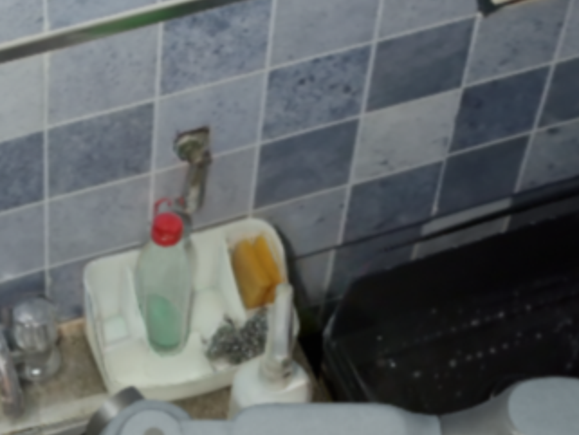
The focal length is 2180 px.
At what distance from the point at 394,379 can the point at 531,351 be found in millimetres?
156

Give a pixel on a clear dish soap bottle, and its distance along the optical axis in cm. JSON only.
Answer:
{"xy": [165, 269], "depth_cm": 216.5}

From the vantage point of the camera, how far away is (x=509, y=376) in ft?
7.63

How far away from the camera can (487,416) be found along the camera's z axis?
73.53 inches

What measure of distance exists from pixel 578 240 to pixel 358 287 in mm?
270

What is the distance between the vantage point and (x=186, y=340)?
7.528ft

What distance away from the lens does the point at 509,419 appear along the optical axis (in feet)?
6.07

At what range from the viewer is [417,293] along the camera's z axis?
92.46 inches

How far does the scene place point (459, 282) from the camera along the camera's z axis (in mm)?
2366

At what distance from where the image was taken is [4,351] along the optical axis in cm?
194.1

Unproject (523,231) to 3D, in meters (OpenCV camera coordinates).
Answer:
(0.251, 0.016, 2.354)

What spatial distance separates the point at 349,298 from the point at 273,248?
0.10 metres

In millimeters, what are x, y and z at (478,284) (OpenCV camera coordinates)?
(206, 73, 2382)

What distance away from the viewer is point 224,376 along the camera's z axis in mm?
2246
